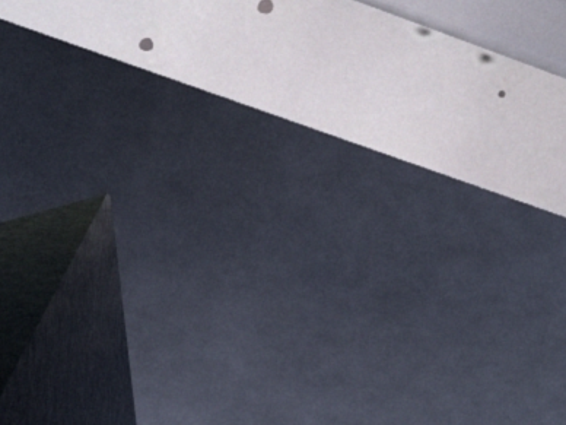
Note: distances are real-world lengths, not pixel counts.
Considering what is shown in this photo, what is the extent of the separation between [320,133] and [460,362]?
0.893ft

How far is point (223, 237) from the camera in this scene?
0.814m

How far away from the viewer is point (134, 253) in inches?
32.83

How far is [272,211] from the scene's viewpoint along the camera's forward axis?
0.794 metres

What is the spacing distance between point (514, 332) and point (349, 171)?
0.736ft

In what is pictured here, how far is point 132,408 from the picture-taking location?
80mm

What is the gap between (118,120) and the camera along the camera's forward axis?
0.762 metres

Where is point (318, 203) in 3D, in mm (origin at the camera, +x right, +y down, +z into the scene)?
(31, -7, 785)

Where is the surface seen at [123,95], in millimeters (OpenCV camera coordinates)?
(-129, -94, 749)

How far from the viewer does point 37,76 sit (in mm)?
748

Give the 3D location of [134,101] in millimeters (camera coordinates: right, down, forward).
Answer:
(-119, -90, 751)

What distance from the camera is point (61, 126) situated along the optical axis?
2.529 ft

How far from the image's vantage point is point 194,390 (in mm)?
918

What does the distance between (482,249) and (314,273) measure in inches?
5.89

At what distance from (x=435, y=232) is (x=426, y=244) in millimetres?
14

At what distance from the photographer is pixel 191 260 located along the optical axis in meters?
0.832
